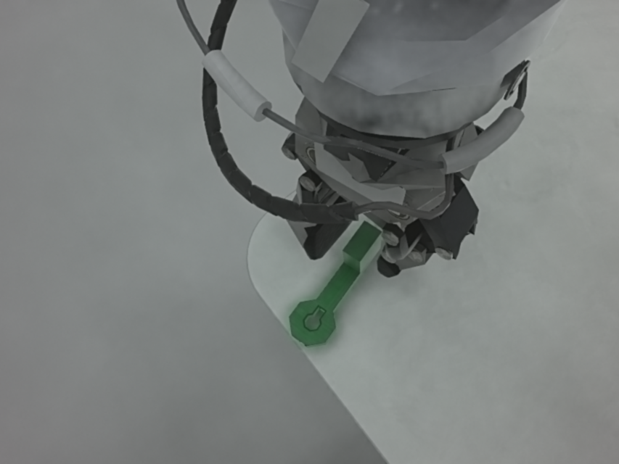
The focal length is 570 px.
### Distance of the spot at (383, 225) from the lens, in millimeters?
252 mm

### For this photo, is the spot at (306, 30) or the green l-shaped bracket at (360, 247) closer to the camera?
The spot at (306, 30)

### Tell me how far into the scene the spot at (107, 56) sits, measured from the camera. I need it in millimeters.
1233 mm

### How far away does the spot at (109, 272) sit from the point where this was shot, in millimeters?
1067 mm

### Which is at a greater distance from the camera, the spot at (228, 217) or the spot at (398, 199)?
The spot at (228, 217)

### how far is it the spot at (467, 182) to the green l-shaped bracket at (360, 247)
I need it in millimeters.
91 mm

